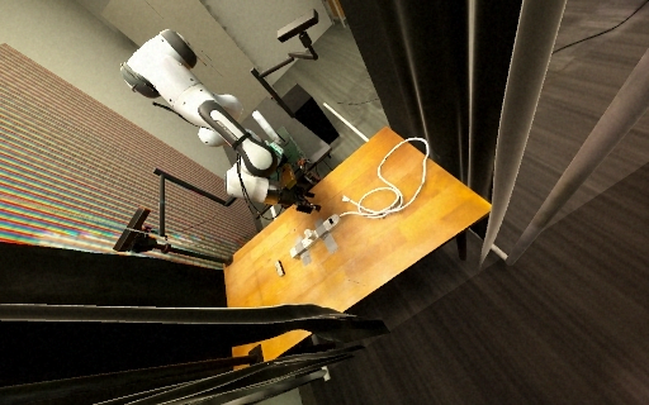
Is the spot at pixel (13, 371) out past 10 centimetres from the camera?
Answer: Yes.
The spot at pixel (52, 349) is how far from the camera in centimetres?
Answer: Approximately 21.5 centimetres.
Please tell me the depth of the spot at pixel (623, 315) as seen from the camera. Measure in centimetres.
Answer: Approximately 90.6 centimetres.
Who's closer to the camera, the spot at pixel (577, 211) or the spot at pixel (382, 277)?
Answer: The spot at pixel (382, 277).
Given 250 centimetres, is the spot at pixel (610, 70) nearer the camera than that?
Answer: Yes.
